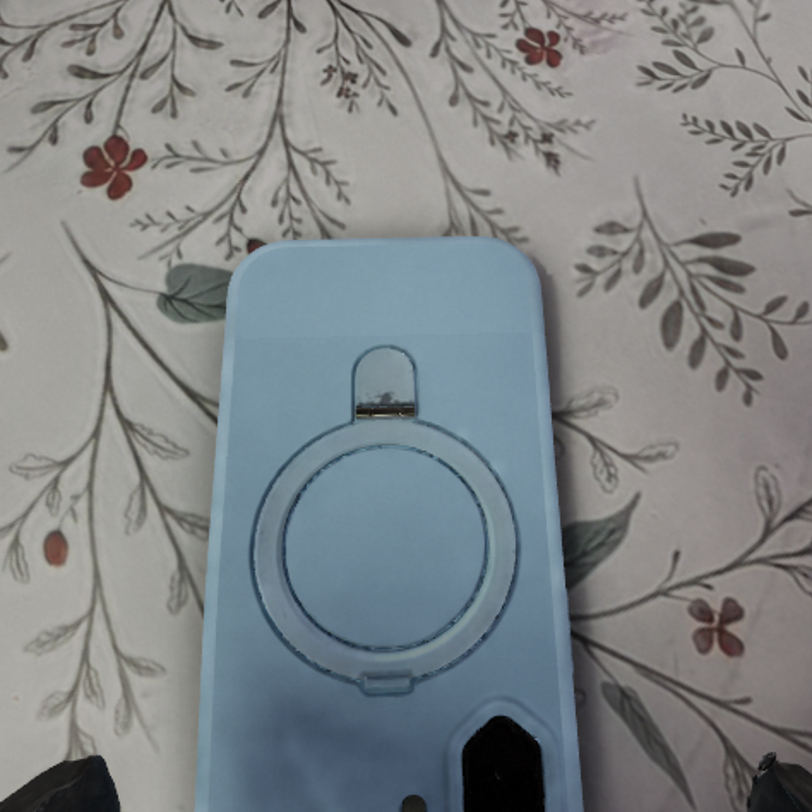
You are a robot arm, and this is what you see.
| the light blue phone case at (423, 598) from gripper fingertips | 41 millimeters |
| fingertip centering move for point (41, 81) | left by 112 millimeters; up by 108 millimeters |
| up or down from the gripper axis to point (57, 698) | down |
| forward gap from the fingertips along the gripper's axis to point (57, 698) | 37 millimeters |
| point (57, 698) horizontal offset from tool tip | left by 82 millimeters |
